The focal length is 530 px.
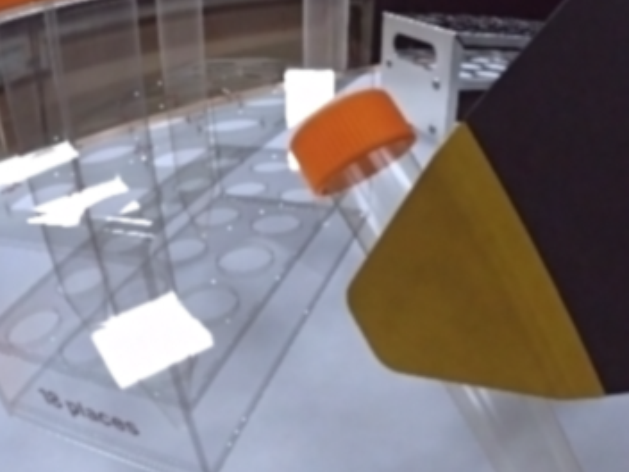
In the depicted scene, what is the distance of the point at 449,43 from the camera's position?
30.7 cm

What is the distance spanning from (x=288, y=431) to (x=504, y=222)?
10.5 cm

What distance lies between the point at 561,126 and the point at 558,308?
20mm

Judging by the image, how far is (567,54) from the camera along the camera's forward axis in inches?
2.09

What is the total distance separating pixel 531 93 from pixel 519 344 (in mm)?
29

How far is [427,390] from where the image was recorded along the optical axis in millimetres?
151

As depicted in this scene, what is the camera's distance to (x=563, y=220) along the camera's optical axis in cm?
5.4

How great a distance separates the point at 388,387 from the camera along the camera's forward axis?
15.4 cm

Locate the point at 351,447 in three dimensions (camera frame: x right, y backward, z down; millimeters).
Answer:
(9, -134, 56)

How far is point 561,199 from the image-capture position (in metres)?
0.05

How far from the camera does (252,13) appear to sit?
167.6cm

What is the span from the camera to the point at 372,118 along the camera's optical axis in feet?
0.28

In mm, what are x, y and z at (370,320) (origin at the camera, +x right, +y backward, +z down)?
(9, -81, 13)

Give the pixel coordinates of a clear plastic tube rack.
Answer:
(15, 304)
